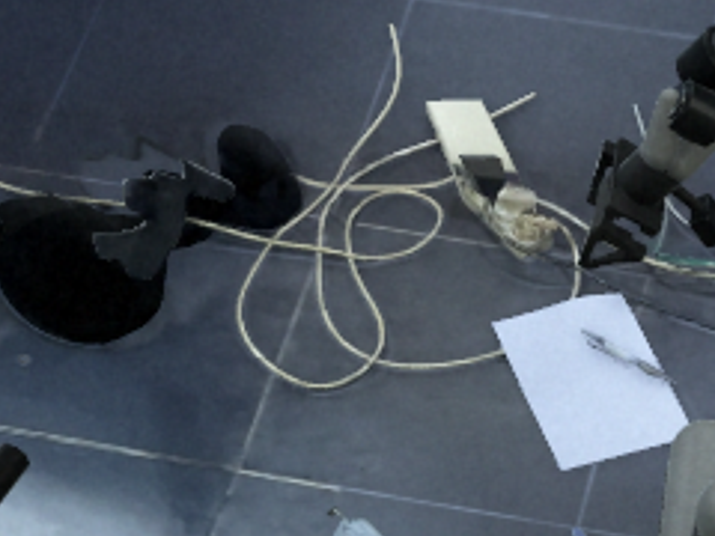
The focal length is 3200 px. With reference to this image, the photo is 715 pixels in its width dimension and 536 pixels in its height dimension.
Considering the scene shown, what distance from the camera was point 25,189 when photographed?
13.553 feet

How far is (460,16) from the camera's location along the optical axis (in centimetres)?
429.0

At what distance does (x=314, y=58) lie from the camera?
425.5 cm

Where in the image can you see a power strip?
(490, 168)

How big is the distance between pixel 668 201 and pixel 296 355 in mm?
518

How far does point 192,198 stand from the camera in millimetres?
4023

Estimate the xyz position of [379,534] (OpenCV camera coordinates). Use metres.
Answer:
(0.025, 0.301, 3.626)

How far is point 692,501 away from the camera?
137.33 inches

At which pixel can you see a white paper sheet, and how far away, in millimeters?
(588, 388), 3848 millimeters

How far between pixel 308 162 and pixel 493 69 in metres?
0.29

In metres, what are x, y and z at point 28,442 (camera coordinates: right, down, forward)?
(-0.392, 0.208, 3.856)

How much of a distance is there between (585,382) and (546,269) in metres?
0.19

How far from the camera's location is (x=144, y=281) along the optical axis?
3971 millimetres

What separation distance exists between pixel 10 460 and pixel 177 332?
1169 millimetres

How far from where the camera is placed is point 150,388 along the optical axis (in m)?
3.90

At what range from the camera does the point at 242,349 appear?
392.8 cm
